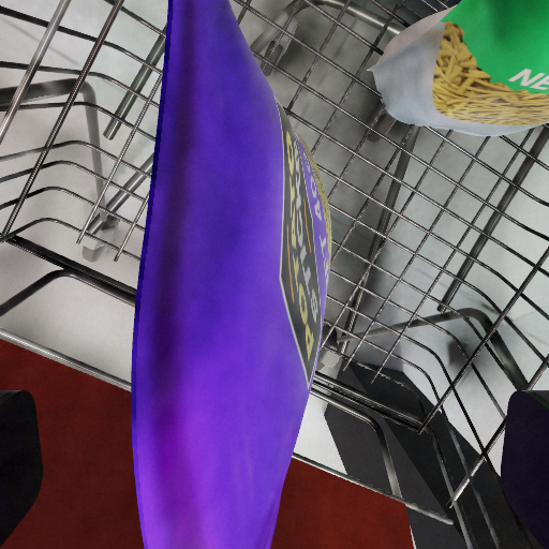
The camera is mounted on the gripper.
camera-to-purple snack packet @ 235,351 distance: 3.6 in
the wire shopping cart @ 277,32 distance to camera: 23.8 in
farther from camera (pixel 268,402 vs pixel 56,133): Pixel 56,133
pixel 268,402 ↔ the wire shopping cart @ 277,32 distance: 25.1 in
depth at pixel 398,472: 21.8 in
closer one (pixel 277,234, pixel 349,495): Pixel 277,234
pixel 498,342 to the purple snack packet @ 235,351 straight line: 11.5 in
